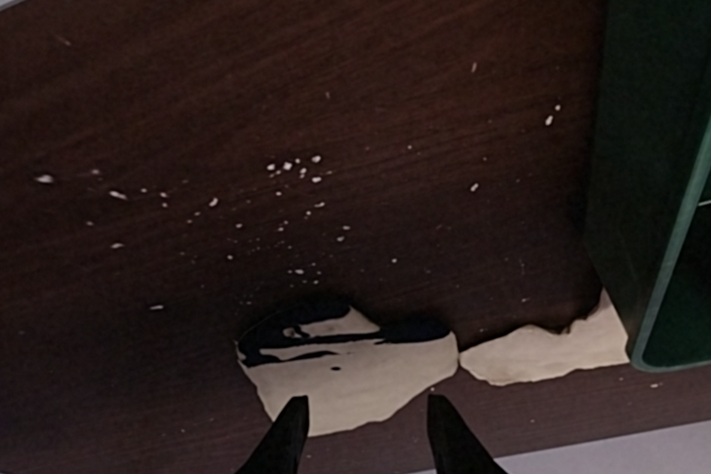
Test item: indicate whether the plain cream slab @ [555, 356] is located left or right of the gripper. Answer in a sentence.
To bring the tool in line with the plain cream slab @ [555, 356], nudge it right.
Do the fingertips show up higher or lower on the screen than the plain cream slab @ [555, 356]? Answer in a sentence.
The fingertips are lower in the photo.
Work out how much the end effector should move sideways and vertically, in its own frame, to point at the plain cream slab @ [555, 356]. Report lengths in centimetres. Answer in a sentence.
The alignment correction needed for the plain cream slab @ [555, 356] in the gripper's frame is 17.2 cm to the right and 15.9 cm down.
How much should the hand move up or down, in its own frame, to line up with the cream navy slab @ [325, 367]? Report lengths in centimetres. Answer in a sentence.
For the arm to point straight at the cream navy slab @ [325, 367], its up/down shift in the gripper's frame is 14.0 cm down.
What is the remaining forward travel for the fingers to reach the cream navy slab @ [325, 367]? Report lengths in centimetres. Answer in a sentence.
To be level with the cream navy slab @ [325, 367], the gripper must still advance 17.9 cm.
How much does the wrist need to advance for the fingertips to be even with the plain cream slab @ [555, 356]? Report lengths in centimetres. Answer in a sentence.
The fingertips would draw even with the plain cream slab @ [555, 356] after a forward move of 21.3 cm.
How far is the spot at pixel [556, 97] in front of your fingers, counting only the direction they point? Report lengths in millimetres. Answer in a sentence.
Along the gripper's pointing direction, the spot at pixel [556, 97] lies ahead of the fingertips by 113 mm.
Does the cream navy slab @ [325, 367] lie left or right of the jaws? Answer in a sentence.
With respect to the fingers, the cream navy slab @ [325, 367] is located on the left.
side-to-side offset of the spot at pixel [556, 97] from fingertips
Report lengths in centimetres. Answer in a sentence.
Laterally, the spot at pixel [556, 97] lies away from the gripper tips by 8.9 cm to the right.
